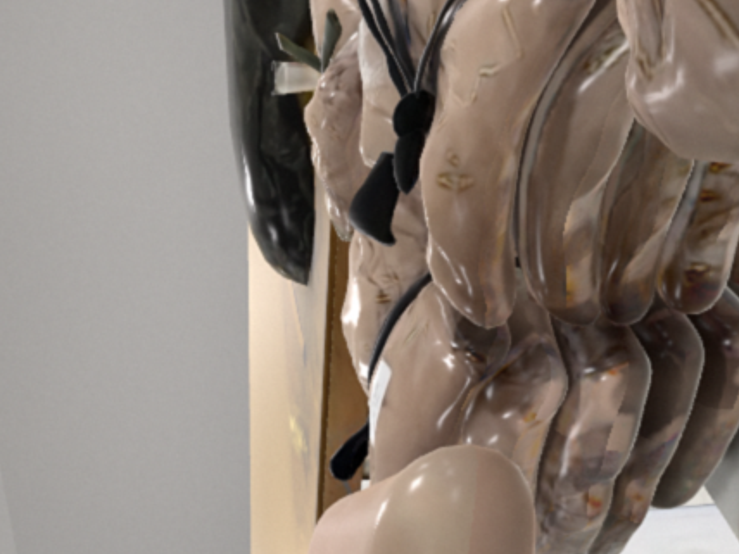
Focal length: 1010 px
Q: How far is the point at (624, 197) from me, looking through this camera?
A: ~39.2 cm
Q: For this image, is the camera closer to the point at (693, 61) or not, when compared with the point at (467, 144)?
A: yes
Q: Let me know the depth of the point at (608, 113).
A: ~36.1 cm
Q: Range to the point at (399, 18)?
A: ~43.5 cm
